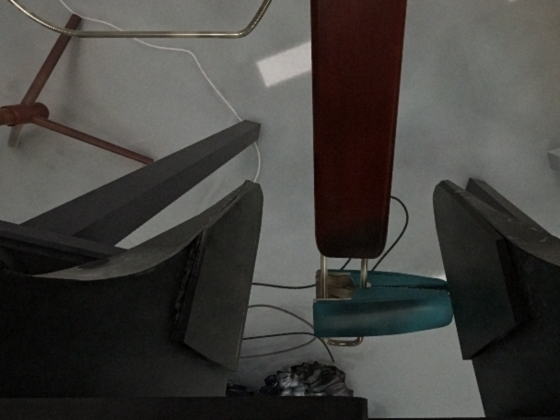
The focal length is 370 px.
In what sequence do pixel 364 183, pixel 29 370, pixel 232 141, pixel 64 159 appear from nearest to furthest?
1. pixel 29 370
2. pixel 364 183
3. pixel 232 141
4. pixel 64 159

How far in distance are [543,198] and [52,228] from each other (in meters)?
1.07

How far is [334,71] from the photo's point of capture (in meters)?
0.11

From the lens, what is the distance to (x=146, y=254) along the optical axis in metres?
0.09

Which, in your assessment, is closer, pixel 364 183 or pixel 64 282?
pixel 64 282

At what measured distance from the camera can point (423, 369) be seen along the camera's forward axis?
1176 millimetres

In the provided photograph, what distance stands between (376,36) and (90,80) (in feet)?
3.59

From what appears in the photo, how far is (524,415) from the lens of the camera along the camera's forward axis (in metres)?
0.08

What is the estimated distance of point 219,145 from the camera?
2.307 ft

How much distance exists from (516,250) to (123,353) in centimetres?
8.1

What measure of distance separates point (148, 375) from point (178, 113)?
39.90 inches

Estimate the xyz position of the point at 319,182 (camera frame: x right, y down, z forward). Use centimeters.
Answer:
(1.5, -1.0, 13.1)

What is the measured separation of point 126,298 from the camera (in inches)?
2.77

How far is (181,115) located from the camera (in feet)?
3.35

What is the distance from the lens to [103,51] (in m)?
1.00

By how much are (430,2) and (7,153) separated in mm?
1188

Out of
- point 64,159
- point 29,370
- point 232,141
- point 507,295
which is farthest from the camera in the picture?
point 64,159

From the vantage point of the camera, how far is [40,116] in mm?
943

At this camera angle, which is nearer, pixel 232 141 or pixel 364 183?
pixel 364 183

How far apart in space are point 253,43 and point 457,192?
90.9 cm

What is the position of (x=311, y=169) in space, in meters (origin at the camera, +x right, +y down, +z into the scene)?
(0.097, -0.112, 1.008)

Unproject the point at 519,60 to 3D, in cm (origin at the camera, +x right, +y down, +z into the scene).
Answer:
(59.4, -37.0, 80.9)

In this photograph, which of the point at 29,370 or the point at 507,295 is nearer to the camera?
the point at 29,370
